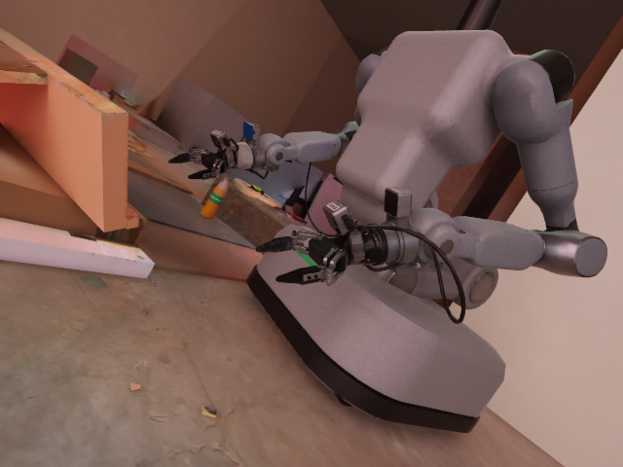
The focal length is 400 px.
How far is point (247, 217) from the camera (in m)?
1.77
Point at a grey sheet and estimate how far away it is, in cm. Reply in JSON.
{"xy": [166, 208], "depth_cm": 143.9}
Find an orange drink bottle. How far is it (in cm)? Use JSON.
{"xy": [216, 200], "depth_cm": 165.6}
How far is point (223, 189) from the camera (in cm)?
165.4
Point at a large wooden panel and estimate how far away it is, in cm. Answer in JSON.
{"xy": [56, 125], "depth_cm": 69.8}
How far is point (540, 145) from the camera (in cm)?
72.1
